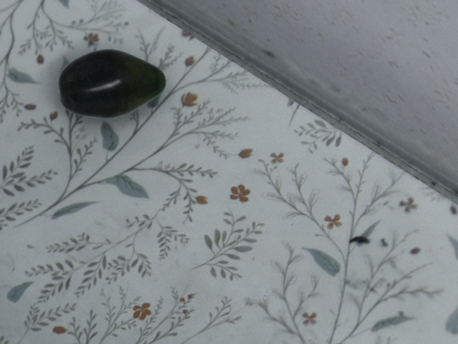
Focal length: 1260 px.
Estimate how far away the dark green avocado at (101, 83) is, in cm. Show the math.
Actual span ~ 9.1 cm
Edges: (57, 83), (165, 83)
Span in the image = 165 - 57 = 108 px
Distance = focal length * actual span / span in the image = 1260 * 9.1 / 108 = 106.2 cm
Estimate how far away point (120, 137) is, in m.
1.060
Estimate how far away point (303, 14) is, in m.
1.097
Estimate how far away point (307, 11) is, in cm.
108.9
